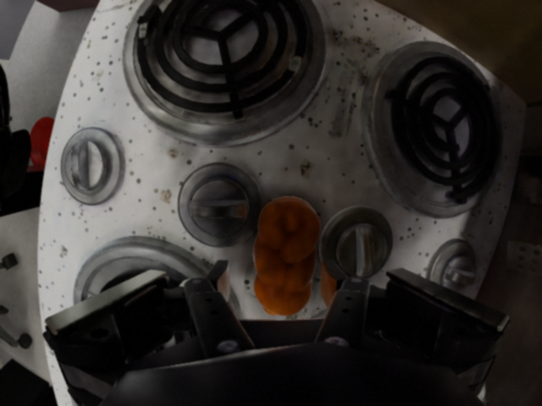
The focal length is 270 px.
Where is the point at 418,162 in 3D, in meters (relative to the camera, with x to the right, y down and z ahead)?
(0.094, -0.026, 0.157)

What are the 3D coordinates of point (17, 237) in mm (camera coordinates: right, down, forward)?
(-939, 127, 705)

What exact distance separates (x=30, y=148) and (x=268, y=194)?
0.435ft

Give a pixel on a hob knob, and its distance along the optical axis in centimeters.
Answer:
(351, 254), 16.9 centimeters

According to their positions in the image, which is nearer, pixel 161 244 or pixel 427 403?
pixel 427 403

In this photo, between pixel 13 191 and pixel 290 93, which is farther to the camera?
pixel 290 93

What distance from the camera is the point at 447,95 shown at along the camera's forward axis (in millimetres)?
151

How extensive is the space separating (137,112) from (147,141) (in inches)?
0.85

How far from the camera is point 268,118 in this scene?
15.3cm

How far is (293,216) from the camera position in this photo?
0.153 meters

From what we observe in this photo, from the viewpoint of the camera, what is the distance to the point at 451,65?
0.149m

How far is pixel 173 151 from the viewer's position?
163 mm

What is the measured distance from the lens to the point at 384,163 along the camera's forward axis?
0.538 feet

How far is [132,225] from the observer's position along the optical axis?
16.8 cm

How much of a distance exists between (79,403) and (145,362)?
1.38 inches

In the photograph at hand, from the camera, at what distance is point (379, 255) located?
0.169 m

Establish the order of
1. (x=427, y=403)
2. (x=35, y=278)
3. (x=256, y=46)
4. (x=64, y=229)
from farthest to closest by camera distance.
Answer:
(x=35, y=278), (x=64, y=229), (x=256, y=46), (x=427, y=403)

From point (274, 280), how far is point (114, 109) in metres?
0.152
